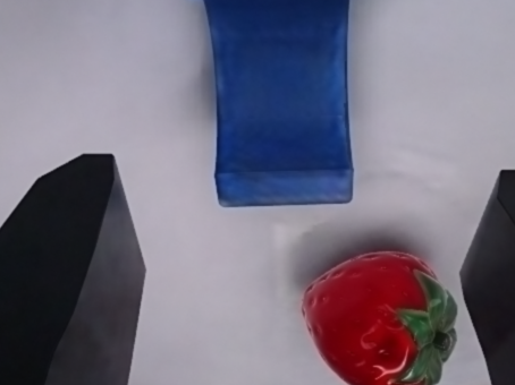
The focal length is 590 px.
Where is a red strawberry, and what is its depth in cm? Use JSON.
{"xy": [371, 340], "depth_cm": 15.4}
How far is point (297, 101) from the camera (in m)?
0.132
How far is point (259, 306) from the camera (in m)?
0.201
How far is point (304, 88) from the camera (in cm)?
13.2
